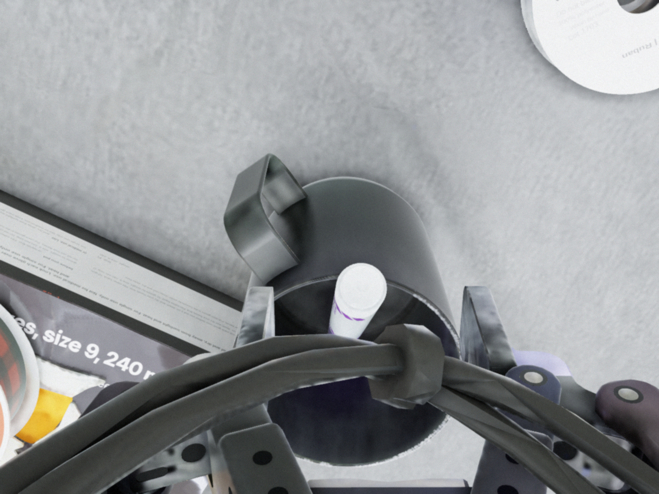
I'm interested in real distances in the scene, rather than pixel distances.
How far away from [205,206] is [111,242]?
0.164 ft

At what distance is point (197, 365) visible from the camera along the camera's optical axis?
0.257 feet

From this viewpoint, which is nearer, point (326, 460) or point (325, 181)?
point (326, 460)

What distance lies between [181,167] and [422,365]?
10.06 inches

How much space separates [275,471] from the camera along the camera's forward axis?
12.3 centimetres

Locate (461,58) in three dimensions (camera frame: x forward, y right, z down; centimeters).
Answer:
(30.2, 5.6, -8.0)

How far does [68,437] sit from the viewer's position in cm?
6.4

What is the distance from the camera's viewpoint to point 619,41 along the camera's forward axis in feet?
0.917

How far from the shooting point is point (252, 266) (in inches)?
9.61

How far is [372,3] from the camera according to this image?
29.3cm

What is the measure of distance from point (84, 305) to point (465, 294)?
0.565 ft

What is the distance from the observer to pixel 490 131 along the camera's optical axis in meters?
0.317

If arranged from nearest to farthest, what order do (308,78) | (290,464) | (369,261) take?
(290,464), (369,261), (308,78)

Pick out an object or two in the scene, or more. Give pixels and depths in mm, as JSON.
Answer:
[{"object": "white marker", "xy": [349, 319], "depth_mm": 214}]

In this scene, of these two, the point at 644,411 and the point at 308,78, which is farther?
the point at 308,78

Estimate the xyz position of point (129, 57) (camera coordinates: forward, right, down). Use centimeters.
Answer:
(30.4, -8.5, -8.1)

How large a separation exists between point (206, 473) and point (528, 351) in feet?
0.261

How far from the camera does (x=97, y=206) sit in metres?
0.334
